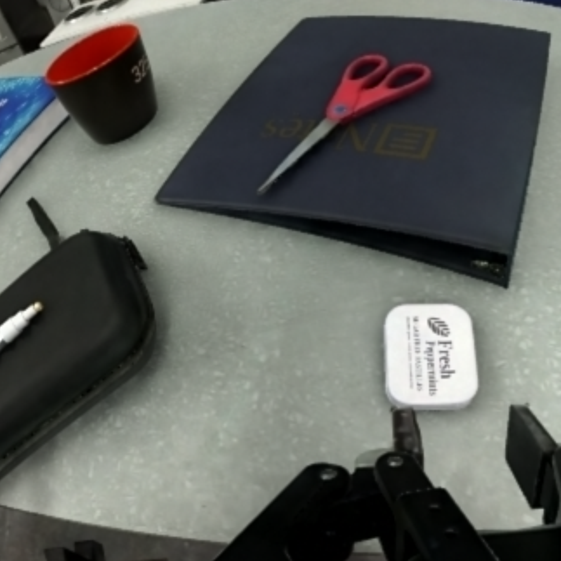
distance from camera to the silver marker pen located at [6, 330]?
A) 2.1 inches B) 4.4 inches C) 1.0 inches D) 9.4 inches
D
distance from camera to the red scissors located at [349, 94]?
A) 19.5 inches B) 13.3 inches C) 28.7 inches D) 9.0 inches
B
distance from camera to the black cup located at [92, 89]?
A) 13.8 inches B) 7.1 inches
A
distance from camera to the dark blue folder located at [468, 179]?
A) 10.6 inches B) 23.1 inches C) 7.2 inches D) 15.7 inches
A
